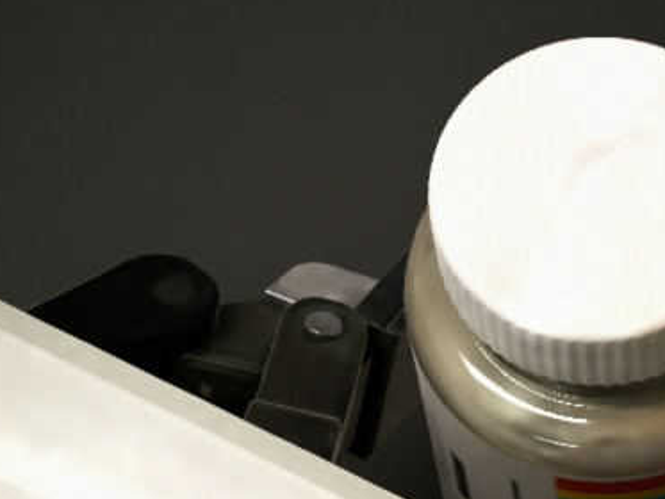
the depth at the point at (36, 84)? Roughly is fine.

About 64 cm

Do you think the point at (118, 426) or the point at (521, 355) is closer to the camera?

The point at (118, 426)

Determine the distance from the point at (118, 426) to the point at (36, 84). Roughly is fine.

About 26 cm

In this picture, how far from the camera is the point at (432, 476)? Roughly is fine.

About 60 cm

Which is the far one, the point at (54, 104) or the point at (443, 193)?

The point at (54, 104)

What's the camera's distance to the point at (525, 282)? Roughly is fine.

About 49 cm

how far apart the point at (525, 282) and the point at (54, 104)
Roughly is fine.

About 16 cm

